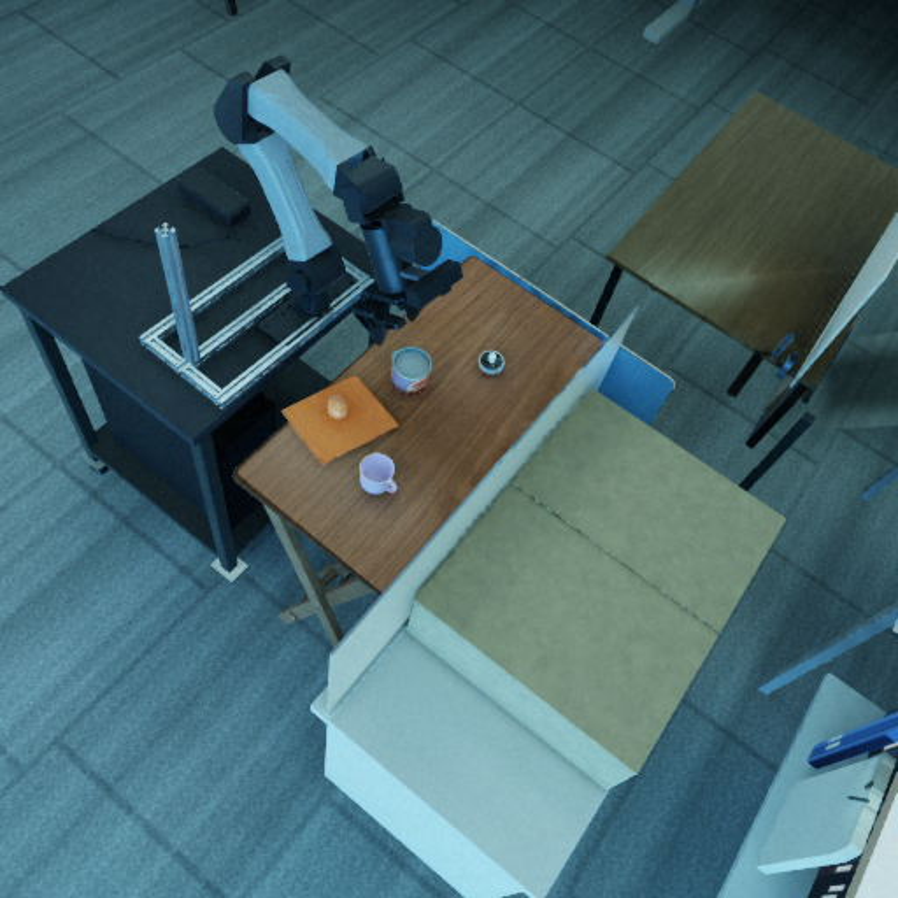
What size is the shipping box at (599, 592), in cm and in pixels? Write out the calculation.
Physical span ~ 51.5 cm
Opposite edges: (506, 710), (703, 463)
Span in pixels = sqrt((703 - 506)**2 + (710 - 463)**2) = 316 px
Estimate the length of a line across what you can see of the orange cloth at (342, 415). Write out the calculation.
Physical span ~ 14.3 cm
Opposite edges: (301, 438), (376, 398)
Span in pixels = sqrt((376 - 301)**2 + (438 - 398)**2) = 85 px
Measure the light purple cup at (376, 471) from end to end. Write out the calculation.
Physical span ~ 6.2 cm
Opposite edges: (375, 452), (378, 492)
Span in pixels = sqrt((378 - 375)**2 + (492 - 452)**2) = 40 px
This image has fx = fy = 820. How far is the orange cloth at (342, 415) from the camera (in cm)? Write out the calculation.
Distance from the camera = focal length * physical span / span in pixels = 820 * 14.3 / 85 = 138.0 cm
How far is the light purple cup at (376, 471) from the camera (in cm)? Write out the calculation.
Distance from the camera = focal length * physical span / span in pixels = 820 * 6.2 / 40 = 127.1 cm
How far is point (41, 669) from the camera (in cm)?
173.9
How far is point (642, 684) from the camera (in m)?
1.15
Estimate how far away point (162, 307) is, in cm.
144.2
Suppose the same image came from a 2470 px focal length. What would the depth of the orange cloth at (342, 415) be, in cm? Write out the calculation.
Distance from the camera = focal length * physical span / span in pixels = 2470 * 14.3 / 85 = 415.5 cm
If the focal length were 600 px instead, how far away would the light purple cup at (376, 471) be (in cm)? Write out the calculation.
Distance from the camera = focal length * physical span / span in pixels = 600 * 6.2 / 40 = 93.0 cm
